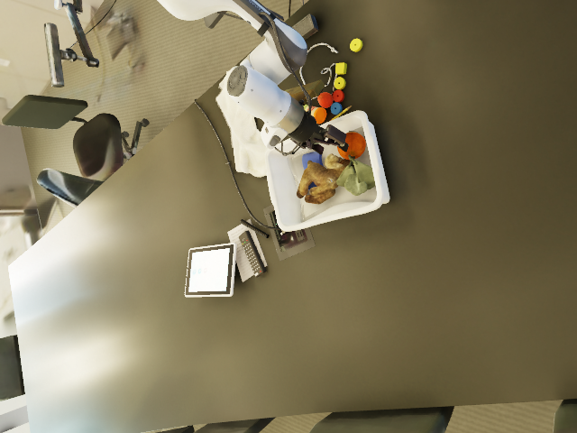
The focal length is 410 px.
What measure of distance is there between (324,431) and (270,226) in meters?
0.648

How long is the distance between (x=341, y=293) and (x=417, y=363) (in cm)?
28.6

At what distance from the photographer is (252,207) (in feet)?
4.780

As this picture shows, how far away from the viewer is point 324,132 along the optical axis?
1.005 m

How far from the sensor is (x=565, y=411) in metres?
0.880

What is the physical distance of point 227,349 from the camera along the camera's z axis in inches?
61.92

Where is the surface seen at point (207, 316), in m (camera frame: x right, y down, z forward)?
(-0.323, 0.399, 1.637)

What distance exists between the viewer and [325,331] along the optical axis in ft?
4.217

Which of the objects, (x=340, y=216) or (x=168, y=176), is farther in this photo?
(x=168, y=176)

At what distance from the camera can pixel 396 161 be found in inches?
43.94

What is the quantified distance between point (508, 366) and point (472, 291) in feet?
0.611

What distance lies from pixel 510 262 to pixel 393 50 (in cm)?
62.1

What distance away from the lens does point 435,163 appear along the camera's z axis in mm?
1052

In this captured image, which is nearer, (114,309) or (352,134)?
(352,134)

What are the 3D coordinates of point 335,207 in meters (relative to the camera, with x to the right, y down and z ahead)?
(0.140, -0.028, 1.210)

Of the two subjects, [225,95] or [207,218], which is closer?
[225,95]

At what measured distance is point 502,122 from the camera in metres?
0.951
